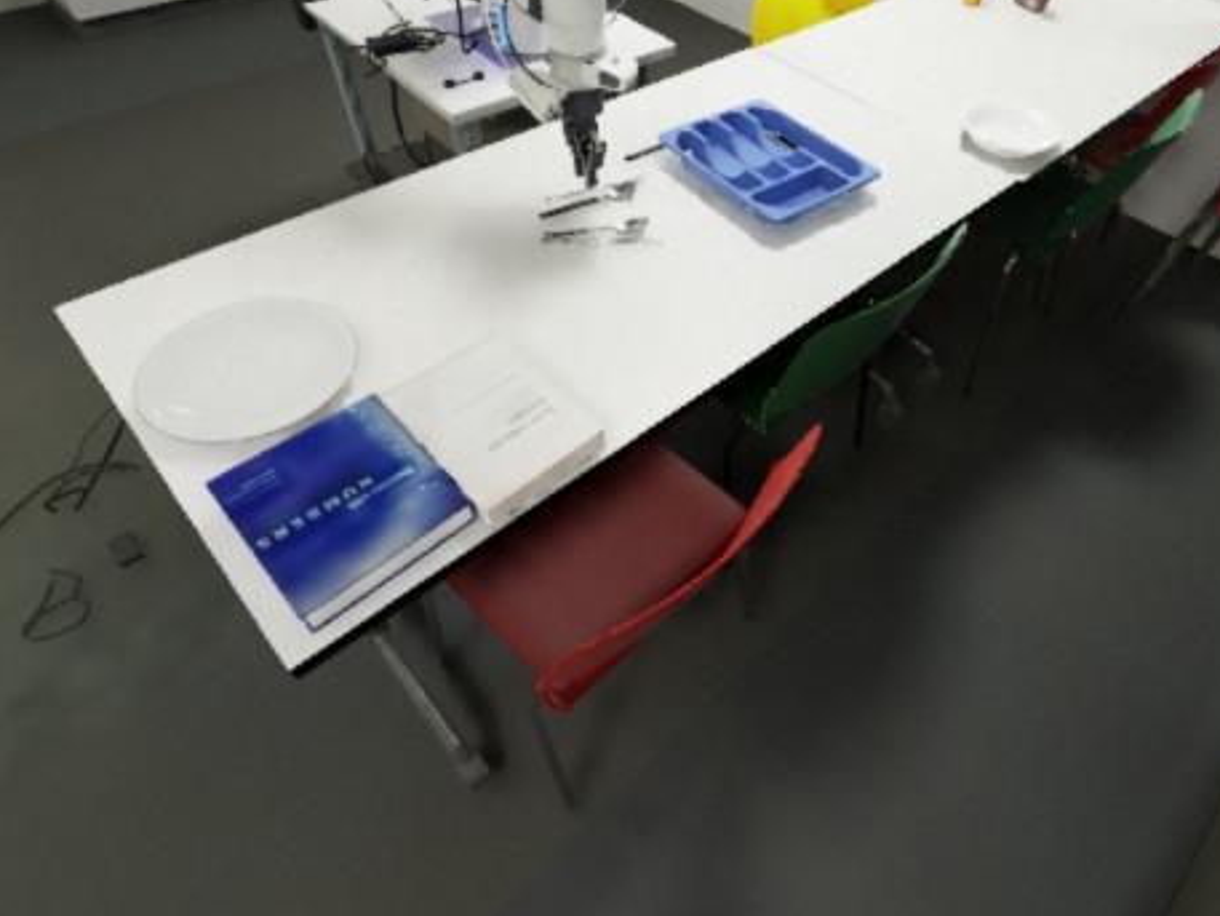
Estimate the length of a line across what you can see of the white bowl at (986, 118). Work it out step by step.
True span: about 20.7 cm
Edge pixels: (960, 112), (1055, 144)
Apparent span = sqrt((1055 - 960)^2 + (144 - 112)^2) = 100 px
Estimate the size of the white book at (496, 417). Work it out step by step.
True span: about 18.4 cm
Edge pixels: (440, 464), (546, 376)
Apparent span = sqrt((546 - 440)^2 + (464 - 376)^2) = 138 px
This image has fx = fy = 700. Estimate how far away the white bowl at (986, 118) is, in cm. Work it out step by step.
Depth = focal length * true span / apparent span = 700 * 20.7 / 100 = 144.9 cm
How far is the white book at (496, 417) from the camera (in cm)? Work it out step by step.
Depth = focal length * true span / apparent span = 700 * 18.4 / 138 = 93.3 cm
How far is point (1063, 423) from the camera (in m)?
2.023
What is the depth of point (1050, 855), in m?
1.330
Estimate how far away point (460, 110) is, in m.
1.400
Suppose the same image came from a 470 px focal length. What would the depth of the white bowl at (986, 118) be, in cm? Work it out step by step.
Depth = focal length * true span / apparent span = 470 * 20.7 / 100 = 97.3 cm
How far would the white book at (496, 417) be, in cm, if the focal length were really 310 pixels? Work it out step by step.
Depth = focal length * true span / apparent span = 310 * 18.4 / 138 = 41.3 cm
